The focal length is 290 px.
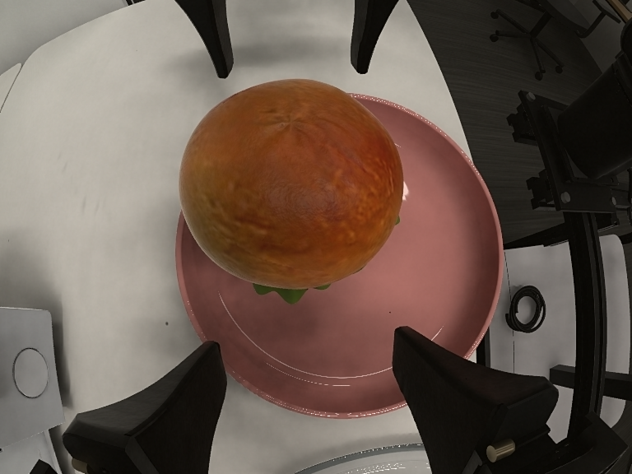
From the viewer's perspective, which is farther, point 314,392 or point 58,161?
point 58,161

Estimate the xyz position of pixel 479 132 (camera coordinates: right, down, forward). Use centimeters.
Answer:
(73.1, -46.6, 110.2)

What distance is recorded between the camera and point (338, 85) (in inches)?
8.89

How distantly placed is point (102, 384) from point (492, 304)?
0.287m

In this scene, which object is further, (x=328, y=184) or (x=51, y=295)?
(x=51, y=295)

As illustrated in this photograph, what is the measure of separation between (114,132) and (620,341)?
3.215ft

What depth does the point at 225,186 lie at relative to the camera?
0.309 ft

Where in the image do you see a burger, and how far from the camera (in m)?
[314,157], 0.095 m

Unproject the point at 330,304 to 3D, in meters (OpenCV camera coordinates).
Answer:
(0.009, 0.043, 0.181)

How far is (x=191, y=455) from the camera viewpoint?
65 millimetres

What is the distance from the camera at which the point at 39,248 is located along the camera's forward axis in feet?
0.598

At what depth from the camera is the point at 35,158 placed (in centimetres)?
20.2

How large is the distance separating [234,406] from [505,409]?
17.4 centimetres

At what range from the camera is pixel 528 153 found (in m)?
1.101

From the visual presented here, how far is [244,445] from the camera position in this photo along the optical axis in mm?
161

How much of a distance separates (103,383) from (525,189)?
1.455 meters

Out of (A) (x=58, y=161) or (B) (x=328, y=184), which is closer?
(B) (x=328, y=184)

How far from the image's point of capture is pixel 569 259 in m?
0.413
